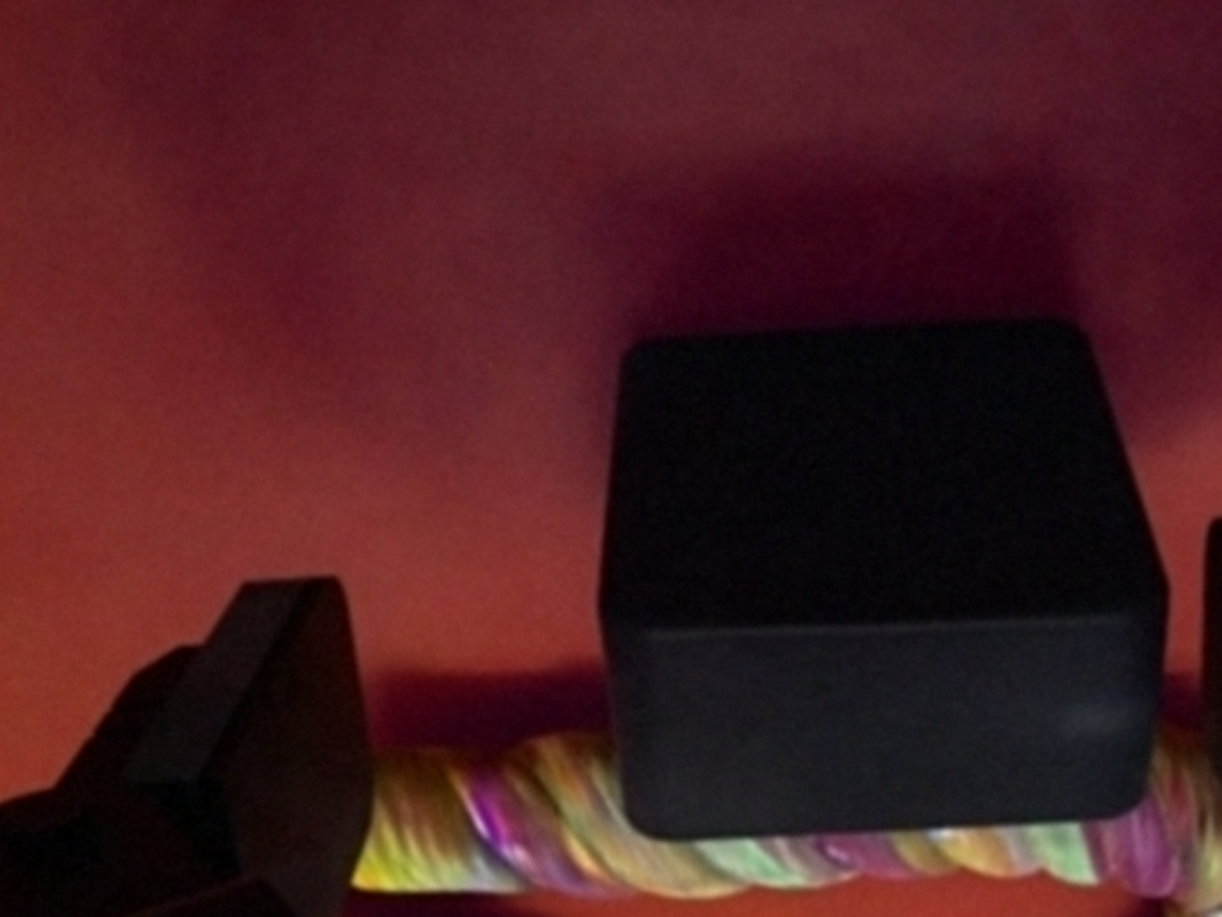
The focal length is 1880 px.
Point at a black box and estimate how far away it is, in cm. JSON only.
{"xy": [874, 587], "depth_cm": 13.8}
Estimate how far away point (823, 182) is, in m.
0.161
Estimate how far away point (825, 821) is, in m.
0.147
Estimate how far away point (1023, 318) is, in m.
0.169
